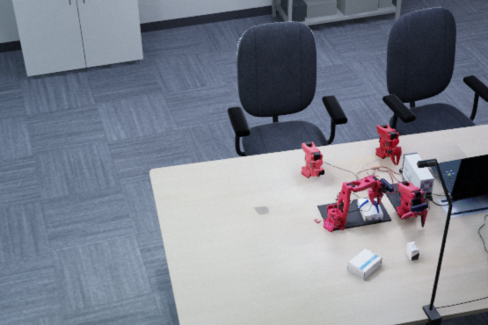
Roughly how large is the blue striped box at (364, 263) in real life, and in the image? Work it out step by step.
Physical span: about 14.3 cm
Edges: (353, 273), (376, 253)
Apparent span = sqrt((376 - 353)^2 + (273 - 253)^2) = 30 px
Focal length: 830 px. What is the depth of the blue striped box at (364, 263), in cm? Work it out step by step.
Distance = focal length * physical span / apparent span = 830 * 14.3 / 30 = 395.6 cm
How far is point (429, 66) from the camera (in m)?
5.103
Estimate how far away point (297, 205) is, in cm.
410.0
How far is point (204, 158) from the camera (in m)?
5.628
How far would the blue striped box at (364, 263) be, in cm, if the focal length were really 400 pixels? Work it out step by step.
Distance = focal length * physical span / apparent span = 400 * 14.3 / 30 = 190.7 cm
